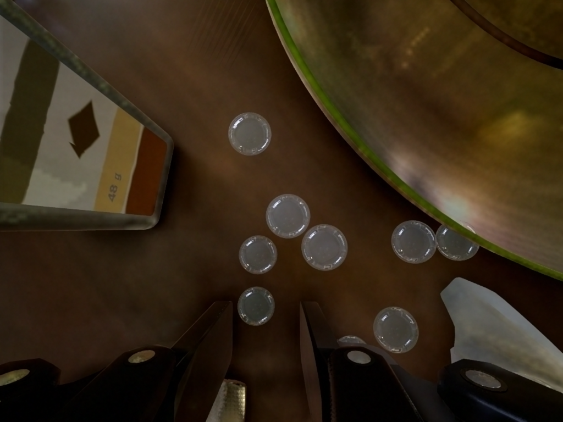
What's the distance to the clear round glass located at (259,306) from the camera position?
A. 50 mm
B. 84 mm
B

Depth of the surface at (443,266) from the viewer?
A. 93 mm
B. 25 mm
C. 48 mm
A

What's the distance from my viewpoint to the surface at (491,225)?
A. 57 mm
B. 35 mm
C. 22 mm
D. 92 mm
D

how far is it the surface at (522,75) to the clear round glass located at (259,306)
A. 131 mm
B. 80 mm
A

